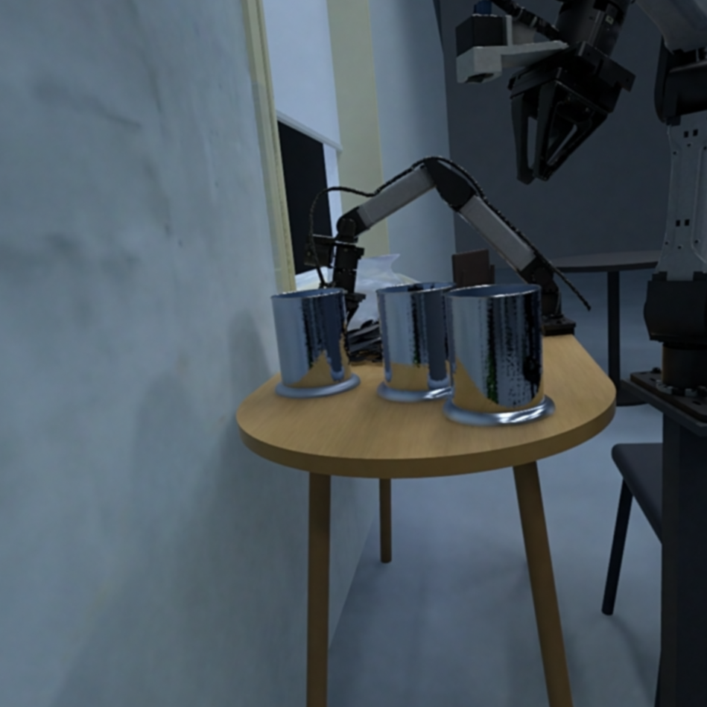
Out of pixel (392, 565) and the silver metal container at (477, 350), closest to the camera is the silver metal container at (477, 350).
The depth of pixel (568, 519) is 1.93 m.
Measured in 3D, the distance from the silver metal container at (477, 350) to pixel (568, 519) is 1.42 m.
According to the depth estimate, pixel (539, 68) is 0.51 m from the camera.
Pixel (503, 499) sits 2.12 m from the camera.
